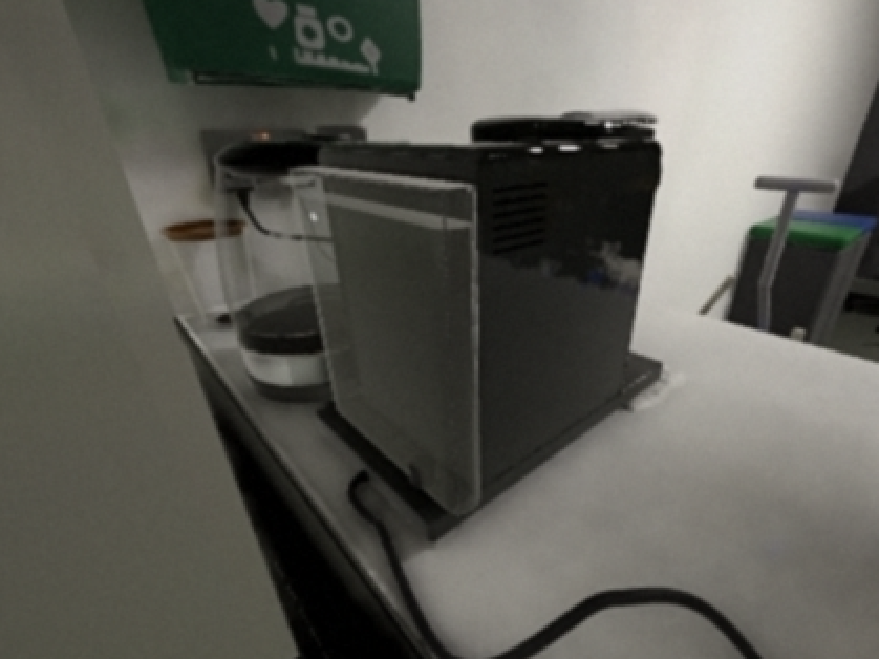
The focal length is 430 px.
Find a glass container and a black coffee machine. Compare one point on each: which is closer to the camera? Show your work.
Glass container: pixel (280, 393), depth ≈ 43.1 cm
Black coffee machine: pixel (529, 244), depth ≈ 25.1 cm
Depths: 25.1 < 43.1
Answer: black coffee machine
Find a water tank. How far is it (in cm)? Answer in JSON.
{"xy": [395, 347], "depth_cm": 26.2}
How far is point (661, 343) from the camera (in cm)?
55.8
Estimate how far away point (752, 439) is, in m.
0.384
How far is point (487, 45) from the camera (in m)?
0.835
